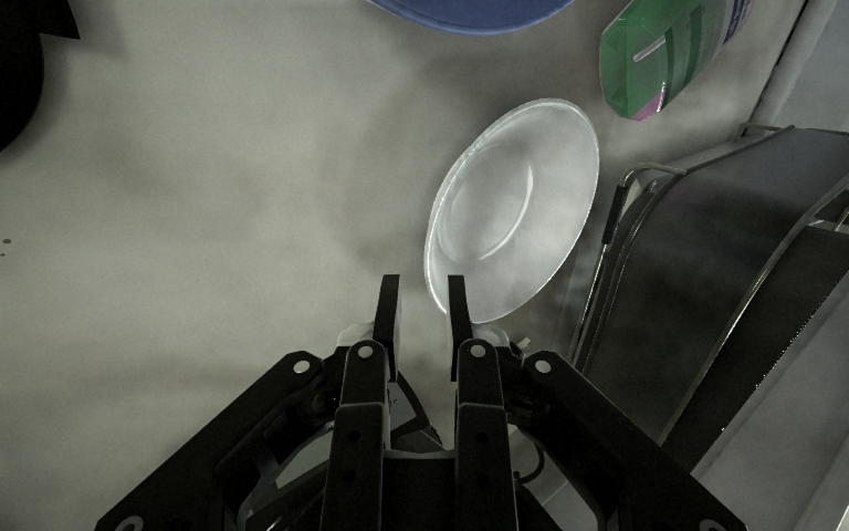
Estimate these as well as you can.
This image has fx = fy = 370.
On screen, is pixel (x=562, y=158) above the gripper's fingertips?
yes
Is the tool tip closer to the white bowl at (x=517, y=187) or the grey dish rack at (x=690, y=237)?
white bowl
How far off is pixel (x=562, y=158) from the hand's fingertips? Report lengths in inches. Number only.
5.6
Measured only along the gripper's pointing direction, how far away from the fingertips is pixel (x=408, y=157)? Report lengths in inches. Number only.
2.5
